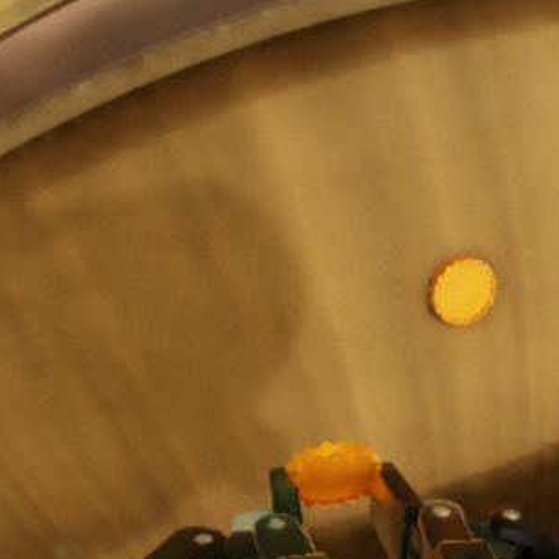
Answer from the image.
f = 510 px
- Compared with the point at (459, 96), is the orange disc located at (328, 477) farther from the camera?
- no
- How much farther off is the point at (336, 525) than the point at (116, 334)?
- ~0.056 metres
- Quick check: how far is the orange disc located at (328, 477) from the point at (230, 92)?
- ~0.146 metres
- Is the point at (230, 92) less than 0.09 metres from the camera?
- no
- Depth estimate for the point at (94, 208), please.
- ~0.203 metres
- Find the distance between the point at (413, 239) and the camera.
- ~0.222 metres
